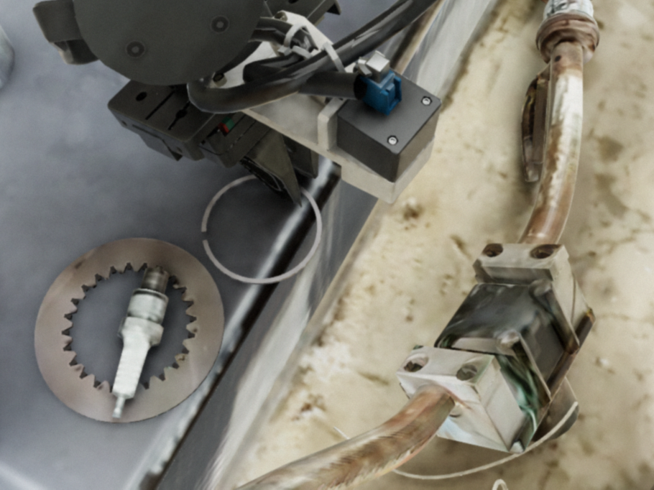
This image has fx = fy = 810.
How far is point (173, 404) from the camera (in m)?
0.394
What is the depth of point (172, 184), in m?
0.447
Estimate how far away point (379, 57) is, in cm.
28.4
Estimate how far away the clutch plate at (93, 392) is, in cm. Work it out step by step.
Actual size ≈ 9.7 cm
Edges: (59, 400), (198, 260)
Apparent size = √((198 - 59)² + (400 - 260)²) = 197 px
Depth = focal length × actual size / apparent size = 810 × 9.7 / 197 = 39.9 cm
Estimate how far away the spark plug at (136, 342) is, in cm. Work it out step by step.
Actual size ≈ 7.7 cm
Edges: (115, 418), (159, 265)
Apparent size = √((159 - 115)² + (418 - 265)²) = 159 px
Depth = focal length × actual size / apparent size = 810 × 7.7 / 159 = 39.2 cm
